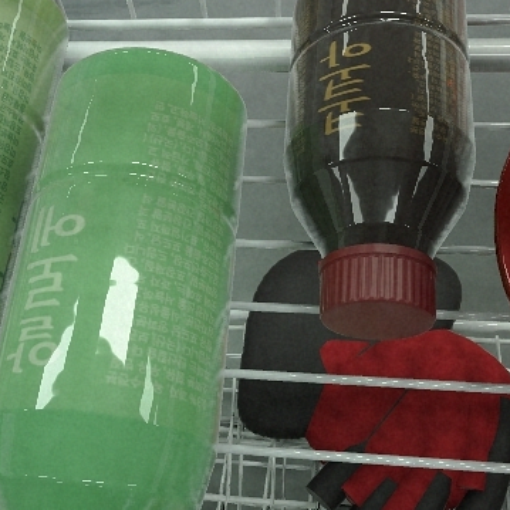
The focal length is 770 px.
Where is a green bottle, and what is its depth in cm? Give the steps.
Pixel: (154, 252)
Edges: (13, 273), (231, 293)
Apparent size = √((231 - 13)² + (293 - 273)²) = 219 px
Physical size ≈ 5.8 cm
Distance from the camera = focal length × physical size / apparent size = 770 × 5.8 / 219 = 20.4 cm
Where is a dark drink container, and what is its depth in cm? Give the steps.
Pixel: (388, 137)
Edges: (286, 111), (473, 111)
Apparent size = 473 - 286 = 187 px
Physical size ≈ 5.3 cm
Distance from the camera = focal length × physical size / apparent size = 770 × 5.3 / 187 = 21.8 cm
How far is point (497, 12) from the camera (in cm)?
75.7
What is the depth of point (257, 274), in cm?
66.1
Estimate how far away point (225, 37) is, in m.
0.786
